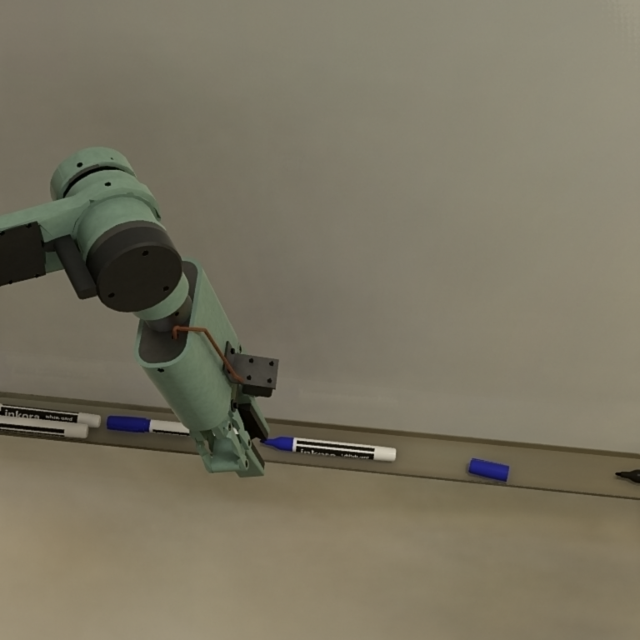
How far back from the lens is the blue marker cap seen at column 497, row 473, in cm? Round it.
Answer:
Roughly 124 centimetres
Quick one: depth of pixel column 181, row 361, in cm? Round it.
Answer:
Roughly 96 centimetres
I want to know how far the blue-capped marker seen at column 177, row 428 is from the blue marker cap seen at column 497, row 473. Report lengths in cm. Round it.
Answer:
Roughly 30 centimetres
